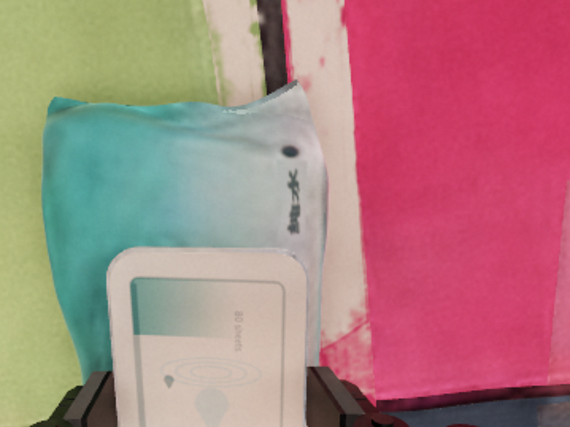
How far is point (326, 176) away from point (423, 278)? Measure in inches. ~2.7 inches
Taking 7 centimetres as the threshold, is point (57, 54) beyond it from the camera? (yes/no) yes
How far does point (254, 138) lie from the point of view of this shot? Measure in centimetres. ~14.6 centimetres
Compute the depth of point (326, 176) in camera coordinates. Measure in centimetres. ~15.4 centimetres
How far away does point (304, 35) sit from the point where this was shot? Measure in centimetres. ~17.7 centimetres
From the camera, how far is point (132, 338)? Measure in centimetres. ~12.9 centimetres
